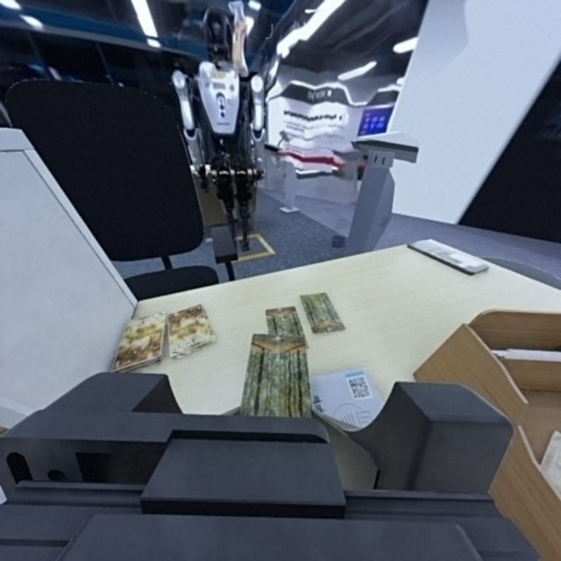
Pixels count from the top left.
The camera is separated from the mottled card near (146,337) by twenty-five centimetres.
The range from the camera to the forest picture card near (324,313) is thirty centimetres.
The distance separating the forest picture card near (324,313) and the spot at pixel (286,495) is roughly twenty-eight centimetres.
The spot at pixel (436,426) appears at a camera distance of four centimetres.
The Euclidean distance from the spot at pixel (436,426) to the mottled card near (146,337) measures thirty-one centimetres.
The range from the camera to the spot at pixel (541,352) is fourteen centimetres.
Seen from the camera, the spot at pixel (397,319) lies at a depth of twenty-nine centimetres.
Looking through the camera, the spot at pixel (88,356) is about nineteen centimetres away.
